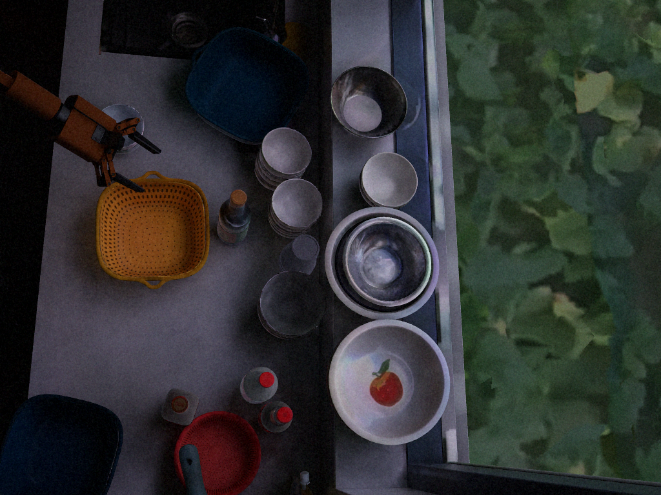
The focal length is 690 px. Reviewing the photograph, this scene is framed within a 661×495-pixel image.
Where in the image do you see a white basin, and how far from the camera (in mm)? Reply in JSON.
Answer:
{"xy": [406, 367], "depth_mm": 1346}

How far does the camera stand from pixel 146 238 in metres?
1.530

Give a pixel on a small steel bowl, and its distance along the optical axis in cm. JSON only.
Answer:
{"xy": [385, 243], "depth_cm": 141.0}

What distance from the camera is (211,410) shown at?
1464 millimetres

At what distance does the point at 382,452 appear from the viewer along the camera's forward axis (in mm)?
1335

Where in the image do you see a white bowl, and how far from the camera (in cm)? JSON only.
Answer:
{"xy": [392, 179], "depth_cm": 146.0}

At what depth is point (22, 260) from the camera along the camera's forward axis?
214.5 cm

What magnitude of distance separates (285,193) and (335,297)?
28.1 centimetres

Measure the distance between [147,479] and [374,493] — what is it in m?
0.497

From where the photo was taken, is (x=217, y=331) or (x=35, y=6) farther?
(x=35, y=6)

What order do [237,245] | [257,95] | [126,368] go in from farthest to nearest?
[257,95], [237,245], [126,368]

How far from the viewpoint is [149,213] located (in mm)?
1546

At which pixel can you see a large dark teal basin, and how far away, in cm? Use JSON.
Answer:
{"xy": [267, 93], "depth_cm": 167.4}

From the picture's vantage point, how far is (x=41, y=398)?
132.9 cm

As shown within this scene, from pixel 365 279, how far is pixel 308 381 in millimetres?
290

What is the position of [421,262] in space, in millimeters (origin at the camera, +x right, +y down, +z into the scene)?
(182, 30, 1375)

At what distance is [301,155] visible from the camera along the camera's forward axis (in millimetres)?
1555

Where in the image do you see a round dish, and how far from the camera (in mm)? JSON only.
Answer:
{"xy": [292, 292], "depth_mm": 1510}

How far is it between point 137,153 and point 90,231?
0.695 feet

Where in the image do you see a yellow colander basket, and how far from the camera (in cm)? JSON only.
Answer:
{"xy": [166, 240], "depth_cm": 153.8}

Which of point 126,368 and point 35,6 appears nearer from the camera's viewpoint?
point 126,368

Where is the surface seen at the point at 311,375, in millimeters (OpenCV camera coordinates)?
(-42, 283, 1524)

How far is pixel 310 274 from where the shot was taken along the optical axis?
158.3 centimetres
